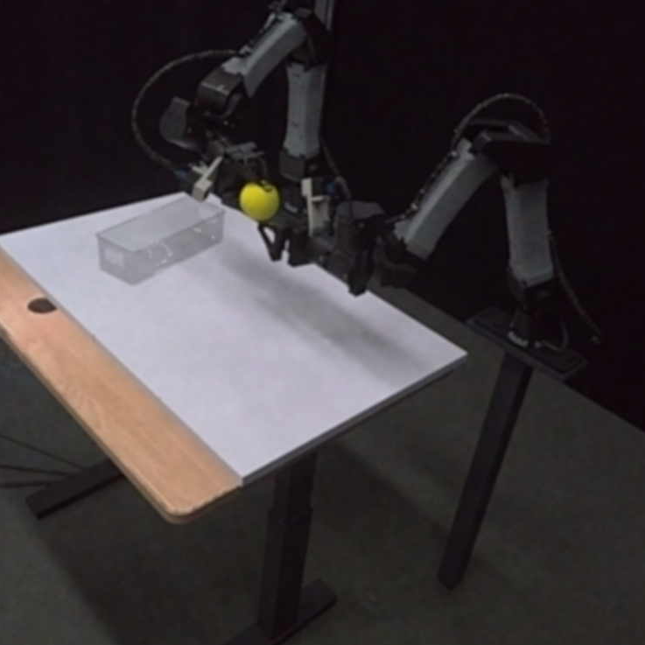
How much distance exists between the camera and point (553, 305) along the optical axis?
1257 millimetres

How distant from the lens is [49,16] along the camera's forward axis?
2.323m

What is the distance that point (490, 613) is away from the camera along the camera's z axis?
5.475 feet

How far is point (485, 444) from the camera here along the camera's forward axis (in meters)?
1.478

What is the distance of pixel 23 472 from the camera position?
6.103 feet

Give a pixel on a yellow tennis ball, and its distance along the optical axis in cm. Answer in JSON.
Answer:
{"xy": [255, 206], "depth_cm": 125.9}

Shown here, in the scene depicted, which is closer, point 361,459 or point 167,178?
point 361,459

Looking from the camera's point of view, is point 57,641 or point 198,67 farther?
point 198,67

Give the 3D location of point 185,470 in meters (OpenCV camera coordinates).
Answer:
(-0.191, 0.205, 1.032)

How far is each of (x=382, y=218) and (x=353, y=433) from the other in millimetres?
1111

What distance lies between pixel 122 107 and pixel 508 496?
182.6 cm

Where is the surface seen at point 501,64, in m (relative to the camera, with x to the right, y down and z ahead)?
(0.540, -0.777, 2.241)

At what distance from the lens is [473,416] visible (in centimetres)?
224.0

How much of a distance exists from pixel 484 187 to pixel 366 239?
142.1 cm

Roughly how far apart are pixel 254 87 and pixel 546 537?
129.7cm

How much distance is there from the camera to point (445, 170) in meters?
1.113

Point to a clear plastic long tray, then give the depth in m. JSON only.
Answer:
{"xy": [168, 227], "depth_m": 1.532}

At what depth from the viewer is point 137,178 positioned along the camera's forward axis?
9.217 feet
